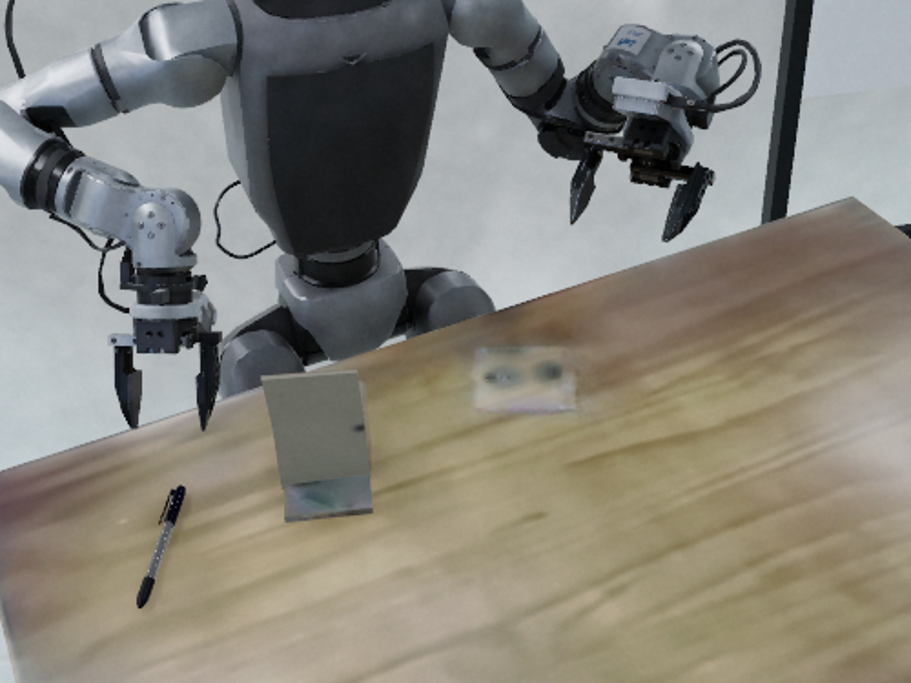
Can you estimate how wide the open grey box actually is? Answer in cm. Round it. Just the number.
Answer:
9
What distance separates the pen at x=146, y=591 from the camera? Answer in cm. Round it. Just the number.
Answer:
115
